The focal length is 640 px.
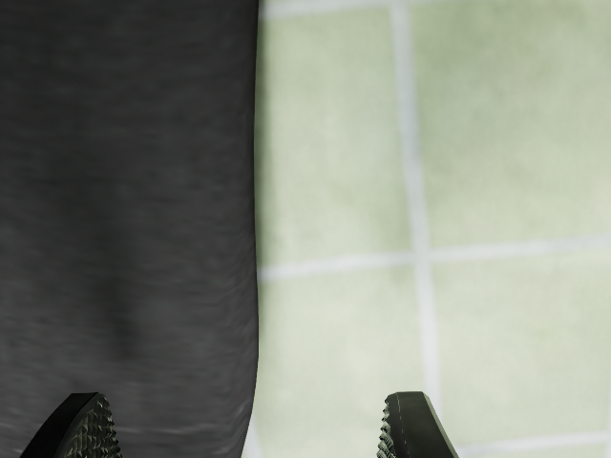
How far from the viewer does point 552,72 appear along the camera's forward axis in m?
0.113

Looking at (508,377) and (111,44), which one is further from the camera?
(508,377)

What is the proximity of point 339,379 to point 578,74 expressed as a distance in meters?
0.073

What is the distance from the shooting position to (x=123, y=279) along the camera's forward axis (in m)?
0.112

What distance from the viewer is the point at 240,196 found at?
0.108 metres

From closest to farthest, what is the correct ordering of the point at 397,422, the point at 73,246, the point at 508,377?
1. the point at 397,422
2. the point at 73,246
3. the point at 508,377

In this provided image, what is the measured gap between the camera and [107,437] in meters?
0.098

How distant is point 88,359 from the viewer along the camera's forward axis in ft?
0.383

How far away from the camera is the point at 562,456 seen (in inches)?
5.46

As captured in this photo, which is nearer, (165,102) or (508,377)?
(165,102)

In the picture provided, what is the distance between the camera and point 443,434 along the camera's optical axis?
0.286 ft

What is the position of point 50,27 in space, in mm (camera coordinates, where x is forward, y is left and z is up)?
(102, 40, 32)

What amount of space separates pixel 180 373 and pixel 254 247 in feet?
0.090

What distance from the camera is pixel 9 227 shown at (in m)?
0.110

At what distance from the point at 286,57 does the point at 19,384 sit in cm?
7.6

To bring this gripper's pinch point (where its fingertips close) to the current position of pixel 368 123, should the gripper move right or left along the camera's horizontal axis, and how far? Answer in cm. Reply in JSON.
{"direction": "right", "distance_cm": 2.0}

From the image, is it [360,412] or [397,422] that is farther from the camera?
[360,412]

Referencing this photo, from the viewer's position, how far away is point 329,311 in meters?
0.127

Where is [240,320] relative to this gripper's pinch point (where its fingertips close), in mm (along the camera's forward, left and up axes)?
(15, 3, 15)

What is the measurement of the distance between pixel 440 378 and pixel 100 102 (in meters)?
0.084

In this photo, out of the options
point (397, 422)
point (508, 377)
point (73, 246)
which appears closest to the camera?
point (397, 422)

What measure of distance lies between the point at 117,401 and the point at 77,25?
0.217 feet

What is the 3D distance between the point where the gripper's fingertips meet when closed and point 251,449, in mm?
40

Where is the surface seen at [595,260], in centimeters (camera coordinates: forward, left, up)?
(12.4, -5.6, -0.6)

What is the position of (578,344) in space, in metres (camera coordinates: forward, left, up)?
(0.130, -0.055, -0.023)
